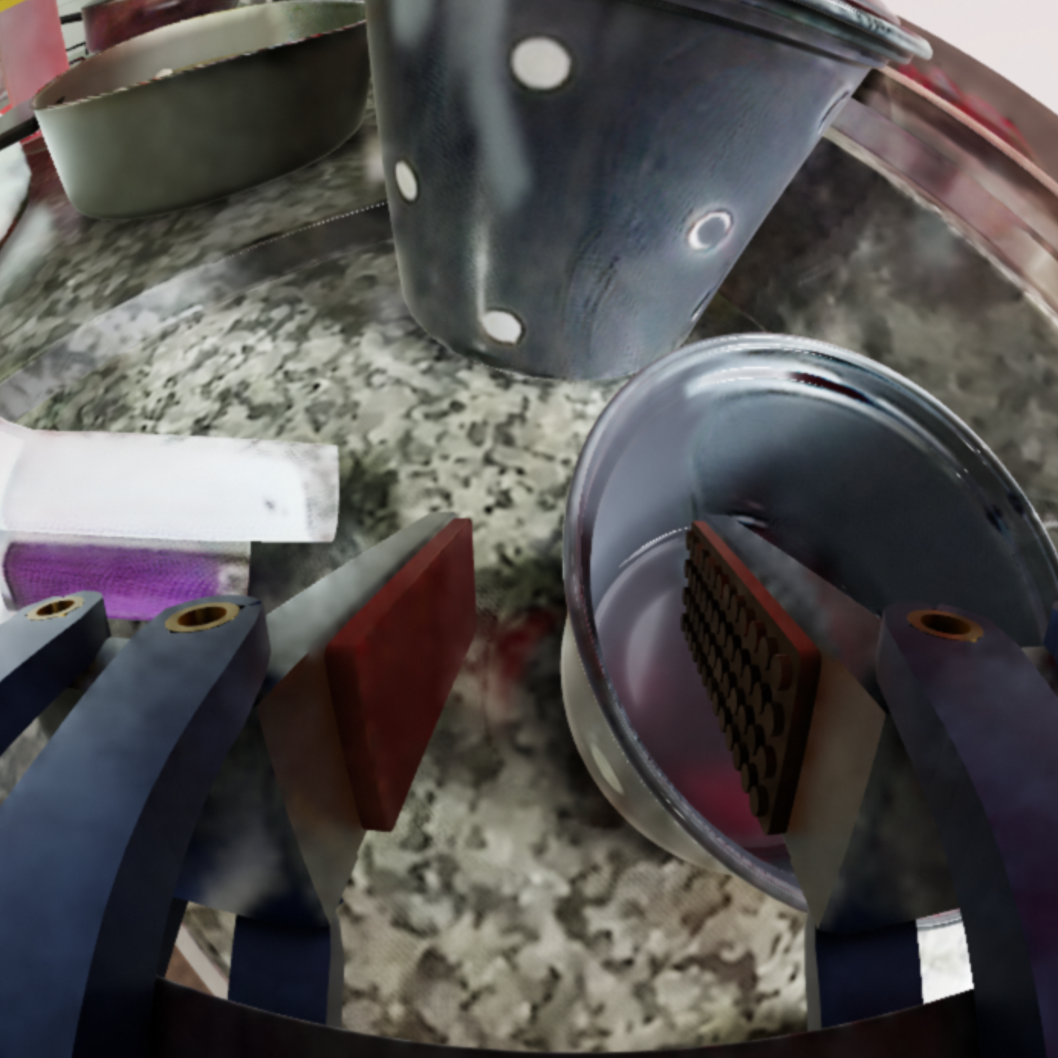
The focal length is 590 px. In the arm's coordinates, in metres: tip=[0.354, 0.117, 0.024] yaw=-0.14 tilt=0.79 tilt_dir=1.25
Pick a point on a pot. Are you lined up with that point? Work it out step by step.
Pot: at (282, 92)
Going straight down, the gripper lands at: (574, 586)
Offset right in the picture ≈ -0.142 m
Offset up in the picture ≈ 0.221 m
Picture right, in the arm's axes = (cos(yaw), sin(yaw)) = (cos(-0.14), sin(-0.14)) = (0.990, -0.140)
Picture up, in the arm's axes = (-sin(yaw), cos(yaw)) = (0.140, 0.990)
Move = offset right × picture right + offset up × picture up = -0.142 × (0.990, -0.140) + 0.221 × (0.140, 0.990) = (-0.110, 0.239) m
Target = tip + move = (0.354, 0.117) + (-0.110, 0.239) = (0.244, 0.356) m
Distance to move = √((-0.110)² + 0.239²) = 0.263 m
Lined up (within 0.02 m)? 0.263 ≥ 0.02, so no
